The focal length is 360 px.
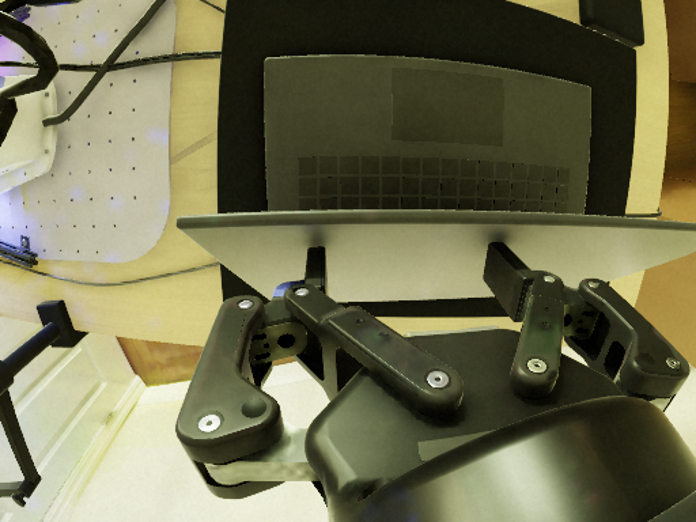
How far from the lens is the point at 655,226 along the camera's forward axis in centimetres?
13.5

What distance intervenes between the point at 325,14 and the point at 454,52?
129 millimetres

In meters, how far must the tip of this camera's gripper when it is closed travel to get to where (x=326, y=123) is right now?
0.182

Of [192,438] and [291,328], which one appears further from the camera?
[291,328]

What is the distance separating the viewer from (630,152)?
1.087 ft

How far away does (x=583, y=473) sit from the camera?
0.101 ft

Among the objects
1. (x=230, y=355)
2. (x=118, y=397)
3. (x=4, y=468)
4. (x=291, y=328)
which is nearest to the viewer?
(x=230, y=355)

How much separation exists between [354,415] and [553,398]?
4.8cm

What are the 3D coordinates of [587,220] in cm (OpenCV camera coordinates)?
(10.6, -1.8, 13.3)

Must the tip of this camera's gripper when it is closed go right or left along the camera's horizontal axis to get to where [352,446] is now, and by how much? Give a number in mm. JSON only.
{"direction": "left", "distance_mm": 27}

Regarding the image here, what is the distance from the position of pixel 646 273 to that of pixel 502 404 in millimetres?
1345

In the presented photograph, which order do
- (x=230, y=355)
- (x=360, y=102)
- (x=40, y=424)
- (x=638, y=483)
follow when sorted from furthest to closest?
1. (x=40, y=424)
2. (x=360, y=102)
3. (x=230, y=355)
4. (x=638, y=483)

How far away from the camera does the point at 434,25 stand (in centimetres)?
28.9

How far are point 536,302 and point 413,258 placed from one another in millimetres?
90

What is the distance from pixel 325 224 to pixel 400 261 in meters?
0.071

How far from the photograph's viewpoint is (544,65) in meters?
0.301

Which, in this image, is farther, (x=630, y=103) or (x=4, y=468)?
(x=4, y=468)

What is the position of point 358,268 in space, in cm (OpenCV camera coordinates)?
(0.6, 0.4, 20.4)

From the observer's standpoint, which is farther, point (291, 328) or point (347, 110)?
point (347, 110)

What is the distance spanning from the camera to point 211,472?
69 mm

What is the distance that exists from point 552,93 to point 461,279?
0.228 m

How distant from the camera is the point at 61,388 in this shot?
1012 mm

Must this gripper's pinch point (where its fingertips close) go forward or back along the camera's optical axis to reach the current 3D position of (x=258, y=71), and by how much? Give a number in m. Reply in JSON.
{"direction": "forward", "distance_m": 0.125}

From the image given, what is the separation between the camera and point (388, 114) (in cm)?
30.2

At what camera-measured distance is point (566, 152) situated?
31.7 cm

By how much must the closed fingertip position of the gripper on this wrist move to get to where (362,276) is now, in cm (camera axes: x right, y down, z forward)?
(-1.9, 1.3, 5.4)

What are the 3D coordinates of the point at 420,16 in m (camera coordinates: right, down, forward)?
(0.070, -0.234, 0.286)
